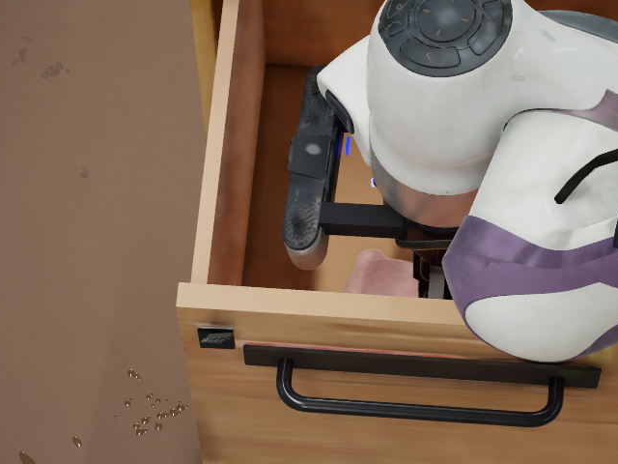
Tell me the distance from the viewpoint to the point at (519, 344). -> 1.26 metres from the camera.
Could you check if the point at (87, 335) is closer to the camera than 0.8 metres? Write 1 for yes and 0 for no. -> 0
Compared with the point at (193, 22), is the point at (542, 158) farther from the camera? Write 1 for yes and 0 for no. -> 0
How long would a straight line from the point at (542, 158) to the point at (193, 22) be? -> It comes to 0.34 metres.
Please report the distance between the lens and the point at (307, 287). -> It's about 1.70 metres away.
